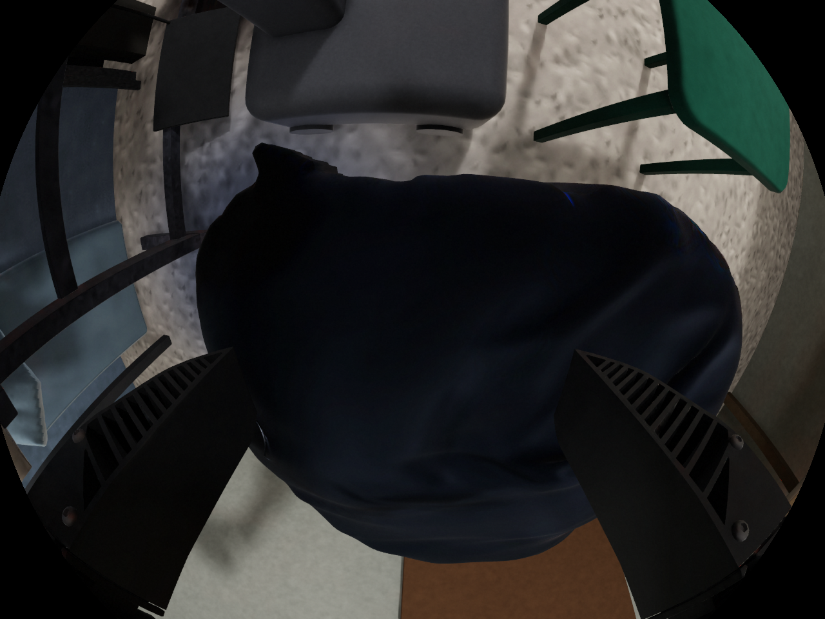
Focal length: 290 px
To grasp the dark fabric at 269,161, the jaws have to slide left.
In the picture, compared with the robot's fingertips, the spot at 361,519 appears lower.
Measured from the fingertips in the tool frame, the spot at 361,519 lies 1.9 inches left, 9.2 inches down and 2.4 inches forward.
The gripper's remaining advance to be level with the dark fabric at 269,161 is 4.8 inches.
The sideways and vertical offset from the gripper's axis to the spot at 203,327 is 5.2 inches left and 1.0 inches down.
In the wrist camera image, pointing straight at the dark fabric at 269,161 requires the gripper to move up.
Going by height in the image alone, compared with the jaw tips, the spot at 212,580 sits lower.
